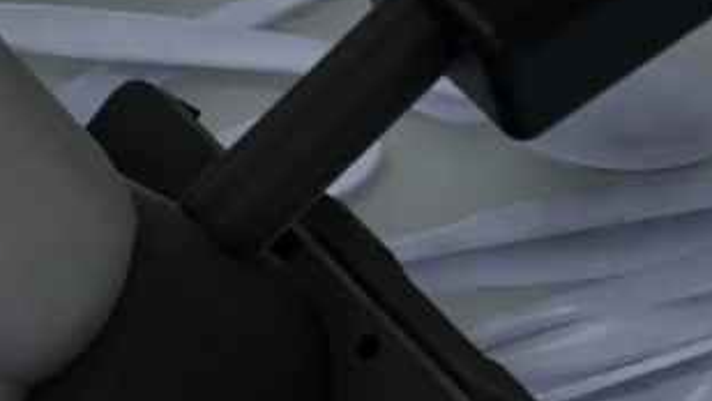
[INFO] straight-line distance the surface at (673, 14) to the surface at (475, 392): 60 mm
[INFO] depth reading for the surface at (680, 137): 974 mm
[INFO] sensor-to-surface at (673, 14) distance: 736 mm
